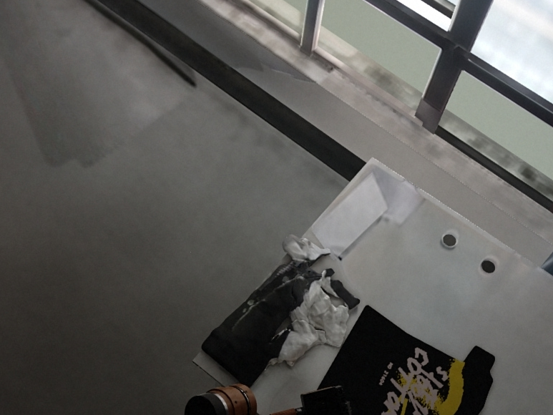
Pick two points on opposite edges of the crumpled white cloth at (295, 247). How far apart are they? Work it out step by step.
True size: about 16.4 cm
Edges: (282, 241), (318, 258)
Size in pixels = sqrt((318 - 282)^2 + (258 - 241)^2) = 40 px
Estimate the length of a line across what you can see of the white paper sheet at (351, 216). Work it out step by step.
True size: about 16.2 cm
Edges: (339, 204), (364, 230)
Size in pixels = sqrt((364 - 339)^2 + (230 - 204)^2) = 36 px
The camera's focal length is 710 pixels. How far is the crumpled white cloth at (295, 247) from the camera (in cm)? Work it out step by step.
Distance from the camera = focal length * true size / size in pixels = 710 * 16.4 / 40 = 291.1 cm
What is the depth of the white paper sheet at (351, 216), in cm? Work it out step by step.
Distance from the camera = focal length * true size / size in pixels = 710 * 16.2 / 36 = 319.5 cm
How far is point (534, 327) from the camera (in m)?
2.90
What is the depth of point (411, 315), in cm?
285.9
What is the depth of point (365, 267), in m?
2.95
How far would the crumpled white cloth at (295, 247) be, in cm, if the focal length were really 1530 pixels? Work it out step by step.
Distance from the camera = focal length * true size / size in pixels = 1530 * 16.4 / 40 = 627.3 cm
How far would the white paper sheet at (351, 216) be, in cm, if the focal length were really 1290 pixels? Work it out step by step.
Distance from the camera = focal length * true size / size in pixels = 1290 * 16.2 / 36 = 580.5 cm
